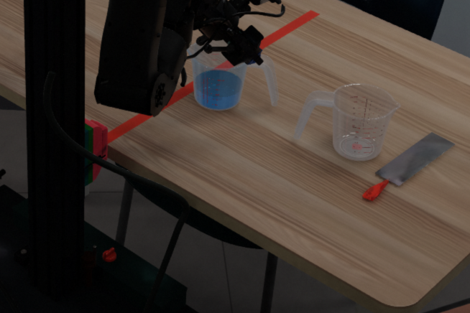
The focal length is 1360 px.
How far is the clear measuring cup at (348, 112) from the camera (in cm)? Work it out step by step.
Actual span: about 10.8 cm
Opposite edges: (335, 149), (360, 83)
Span in the image = sqrt((360 - 335)^2 + (149 - 83)^2) = 71 px
Depth = focal length * actual span / span in the image = 1360 * 10.8 / 71 = 206.9 cm
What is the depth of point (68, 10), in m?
1.820
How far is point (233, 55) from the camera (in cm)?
195.8
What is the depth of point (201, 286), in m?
2.879
